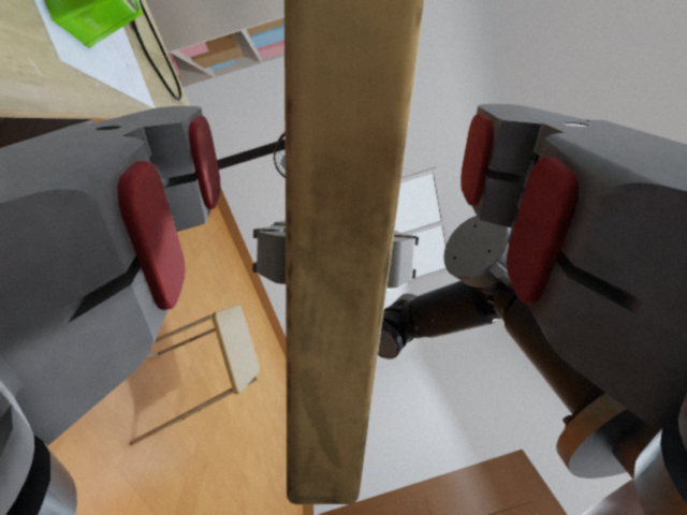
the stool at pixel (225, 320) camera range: 1407mm
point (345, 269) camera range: 157mm
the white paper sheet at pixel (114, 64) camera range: 489mm
